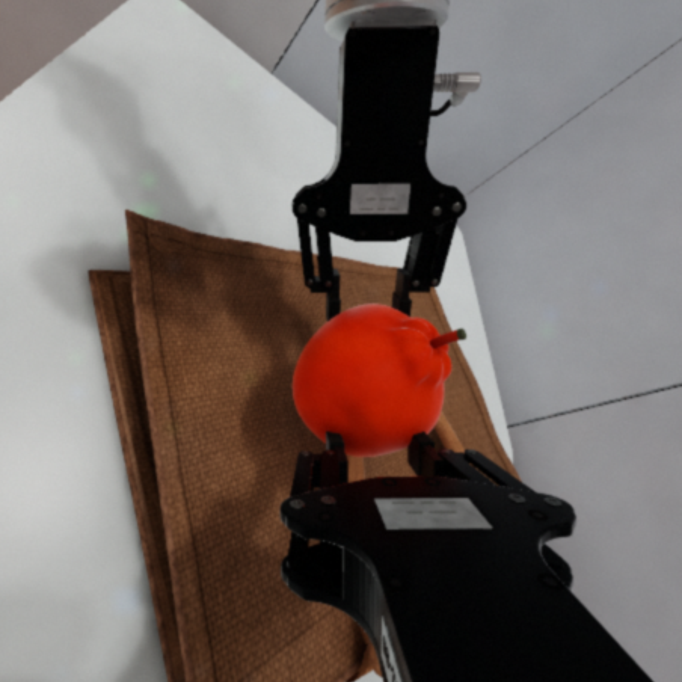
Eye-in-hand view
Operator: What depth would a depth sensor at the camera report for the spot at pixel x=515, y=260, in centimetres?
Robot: 62.9 cm.
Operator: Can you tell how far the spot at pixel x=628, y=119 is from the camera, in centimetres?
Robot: 58.4 cm.
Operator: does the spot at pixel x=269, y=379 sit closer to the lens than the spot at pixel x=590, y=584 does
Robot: Yes.
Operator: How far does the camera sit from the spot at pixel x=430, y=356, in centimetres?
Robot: 18.7 cm.
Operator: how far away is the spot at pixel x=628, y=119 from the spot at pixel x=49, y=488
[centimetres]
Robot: 76.9 cm.
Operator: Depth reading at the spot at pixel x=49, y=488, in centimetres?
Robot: 17.6 cm.
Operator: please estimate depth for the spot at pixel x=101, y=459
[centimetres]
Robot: 19.7 cm.
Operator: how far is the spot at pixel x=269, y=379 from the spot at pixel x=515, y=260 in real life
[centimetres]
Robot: 50.1 cm.
